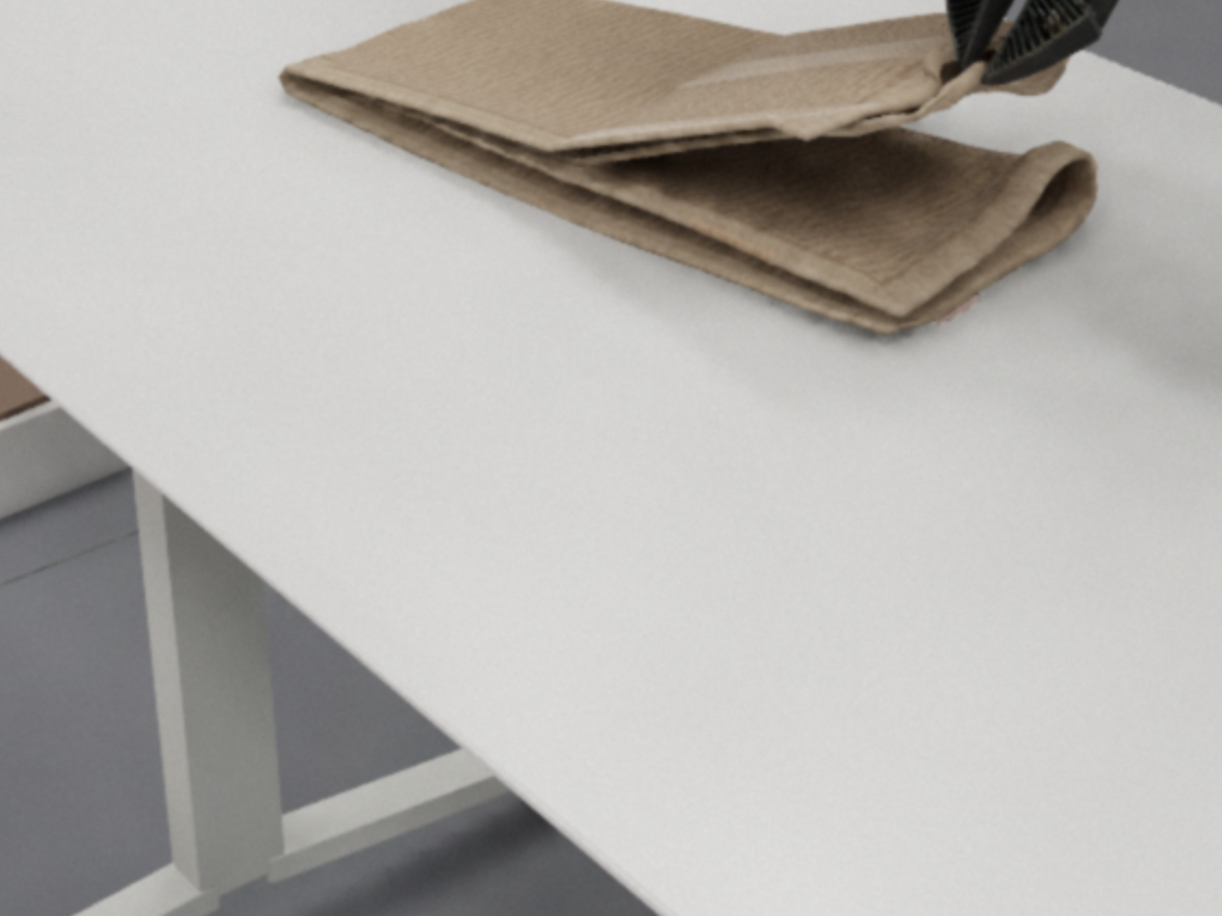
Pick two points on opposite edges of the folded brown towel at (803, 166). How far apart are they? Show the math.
Physical size ≈ 35.2 cm
Opposite edges: (375, 136), (1097, 187)
Size in pixels = √((1097 - 375)² + (187 - 136)²) = 724 px
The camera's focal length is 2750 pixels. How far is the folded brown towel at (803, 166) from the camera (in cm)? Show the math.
Distance = focal length · physical size / size in pixels = 2750 · 35.2 / 724 = 133.7 cm
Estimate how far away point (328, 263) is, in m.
1.26
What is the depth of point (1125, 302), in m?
1.19
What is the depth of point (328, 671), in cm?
229.6
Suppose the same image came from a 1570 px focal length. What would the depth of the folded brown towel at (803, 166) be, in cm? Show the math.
Distance = focal length · physical size / size in pixels = 1570 · 35.2 / 724 = 76.3 cm
